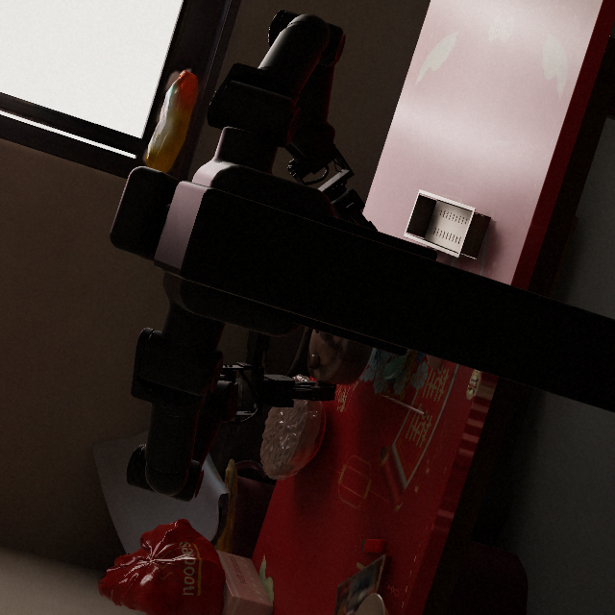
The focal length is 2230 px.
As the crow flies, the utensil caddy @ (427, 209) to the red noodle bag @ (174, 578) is three feet.
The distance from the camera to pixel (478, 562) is seventeen feet.
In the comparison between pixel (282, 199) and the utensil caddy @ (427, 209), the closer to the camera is pixel (282, 199).
